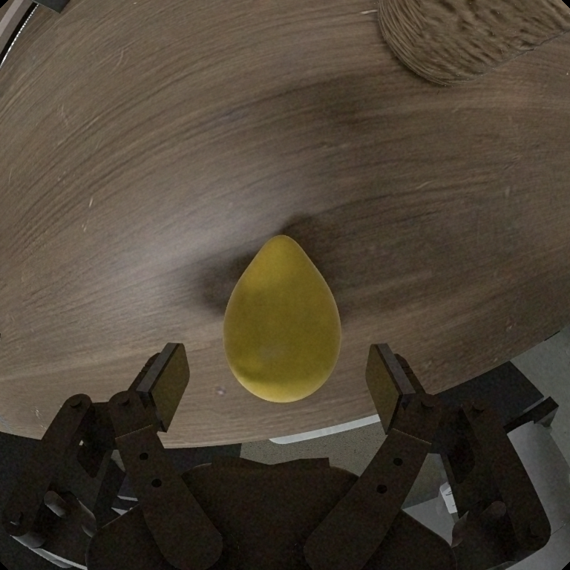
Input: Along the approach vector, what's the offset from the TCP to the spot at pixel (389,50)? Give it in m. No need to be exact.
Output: 0.04 meters.
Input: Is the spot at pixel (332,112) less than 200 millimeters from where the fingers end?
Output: Yes.
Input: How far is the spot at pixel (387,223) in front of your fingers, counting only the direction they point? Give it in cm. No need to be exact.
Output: 4 centimeters.
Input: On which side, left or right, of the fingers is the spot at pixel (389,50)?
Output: Right.
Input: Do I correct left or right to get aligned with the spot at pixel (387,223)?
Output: Right.
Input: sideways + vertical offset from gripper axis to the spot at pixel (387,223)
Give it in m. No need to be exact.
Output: Right: 0.06 meters, up: 0.06 meters.
